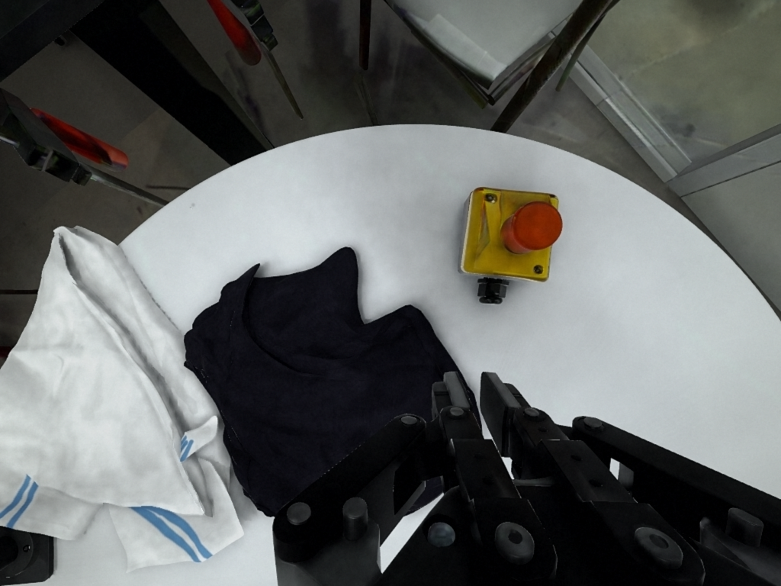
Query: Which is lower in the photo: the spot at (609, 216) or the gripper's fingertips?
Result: The gripper's fingertips
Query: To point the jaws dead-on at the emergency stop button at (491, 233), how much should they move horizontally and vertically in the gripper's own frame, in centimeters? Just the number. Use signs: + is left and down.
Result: (-4.5, -8.3)
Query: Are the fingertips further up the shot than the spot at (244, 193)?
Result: Nope
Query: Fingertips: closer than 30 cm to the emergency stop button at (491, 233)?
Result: Yep
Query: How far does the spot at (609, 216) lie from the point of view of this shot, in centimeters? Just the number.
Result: 33.6
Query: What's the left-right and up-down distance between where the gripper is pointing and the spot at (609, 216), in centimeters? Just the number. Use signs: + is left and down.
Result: (-18.6, -10.2)
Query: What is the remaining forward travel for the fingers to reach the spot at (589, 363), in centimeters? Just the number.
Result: 17.0
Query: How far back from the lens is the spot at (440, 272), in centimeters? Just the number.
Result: 33.5
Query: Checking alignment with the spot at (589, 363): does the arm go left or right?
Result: right
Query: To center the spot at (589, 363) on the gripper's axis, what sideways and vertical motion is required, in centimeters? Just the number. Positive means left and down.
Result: (-16.4, 5.0)
